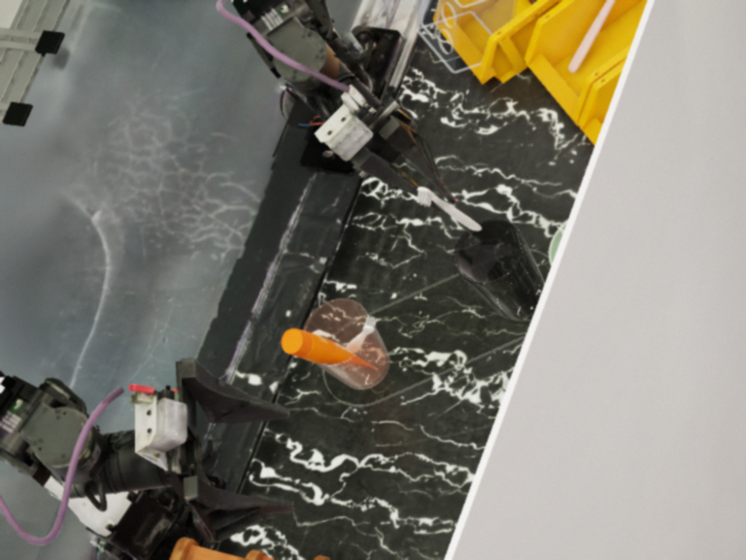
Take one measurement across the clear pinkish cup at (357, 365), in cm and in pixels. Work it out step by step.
True size ≈ 6.8 cm
Opposite edges: (336, 378), (387, 349)
Apparent size = √((387 - 336)² + (378 - 349)²) = 59 px
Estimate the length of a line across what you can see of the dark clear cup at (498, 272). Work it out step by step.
True size ≈ 7.8 cm
Opposite edges: (477, 294), (527, 244)
Apparent size = √((527 - 477)² + (294 - 244)²) = 71 px
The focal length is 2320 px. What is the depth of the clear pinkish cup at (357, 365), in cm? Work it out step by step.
Distance = focal length × true size / apparent size = 2320 × 6.8 / 59 = 267.4 cm
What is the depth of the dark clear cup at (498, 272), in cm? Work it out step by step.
Distance = focal length × true size / apparent size = 2320 × 7.8 / 71 = 254.9 cm
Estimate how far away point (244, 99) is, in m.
2.928
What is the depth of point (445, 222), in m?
2.725
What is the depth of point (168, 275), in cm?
284.5
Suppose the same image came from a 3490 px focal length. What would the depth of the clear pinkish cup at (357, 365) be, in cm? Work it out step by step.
Distance = focal length × true size / apparent size = 3490 × 6.8 / 59 = 402.2 cm
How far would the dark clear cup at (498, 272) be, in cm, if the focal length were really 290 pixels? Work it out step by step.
Distance = focal length × true size / apparent size = 290 × 7.8 / 71 = 31.9 cm
